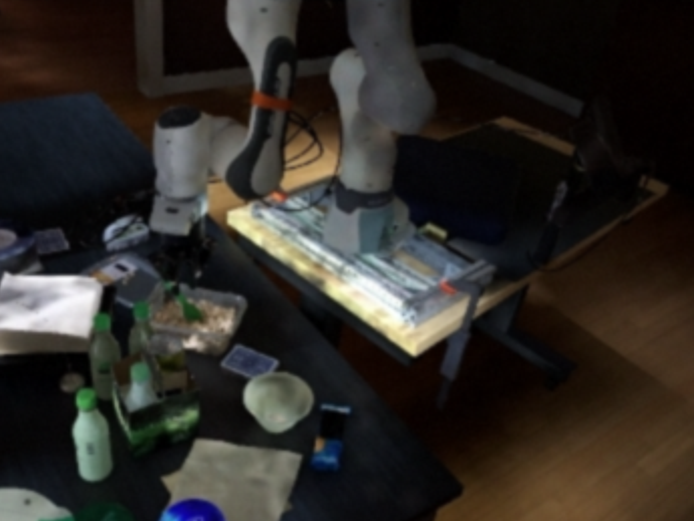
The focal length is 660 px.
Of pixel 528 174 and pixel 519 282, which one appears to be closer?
pixel 519 282

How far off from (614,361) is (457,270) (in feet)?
4.676

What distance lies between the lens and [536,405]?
90.83 inches

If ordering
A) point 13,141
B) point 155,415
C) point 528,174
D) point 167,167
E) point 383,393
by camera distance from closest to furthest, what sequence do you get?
point 155,415 < point 167,167 < point 13,141 < point 528,174 < point 383,393

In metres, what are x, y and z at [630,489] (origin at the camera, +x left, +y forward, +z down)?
(-0.874, 2.061, 0.708)

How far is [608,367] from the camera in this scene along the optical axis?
8.315ft

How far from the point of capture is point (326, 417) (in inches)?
44.40

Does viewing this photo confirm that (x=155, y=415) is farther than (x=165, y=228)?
No

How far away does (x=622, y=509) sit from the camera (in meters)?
1.993

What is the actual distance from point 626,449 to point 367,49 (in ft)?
5.507

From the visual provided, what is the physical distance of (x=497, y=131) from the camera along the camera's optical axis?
2.222 meters

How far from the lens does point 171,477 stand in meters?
0.989

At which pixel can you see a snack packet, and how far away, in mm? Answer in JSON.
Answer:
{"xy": [334, 419], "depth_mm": 1127}

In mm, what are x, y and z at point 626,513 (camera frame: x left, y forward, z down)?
(-830, 1983, 754)

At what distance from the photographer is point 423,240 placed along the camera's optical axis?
4.976 ft

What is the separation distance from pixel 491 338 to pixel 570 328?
0.362 m

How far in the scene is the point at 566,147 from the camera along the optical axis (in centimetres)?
220.0

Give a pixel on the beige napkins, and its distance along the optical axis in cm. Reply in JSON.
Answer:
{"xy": [264, 493], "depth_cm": 98.7}

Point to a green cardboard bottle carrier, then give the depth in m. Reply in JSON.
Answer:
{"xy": [165, 423], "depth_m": 1.007}

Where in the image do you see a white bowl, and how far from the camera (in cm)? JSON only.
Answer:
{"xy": [300, 399], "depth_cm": 111.3}

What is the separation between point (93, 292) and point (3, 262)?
250 mm
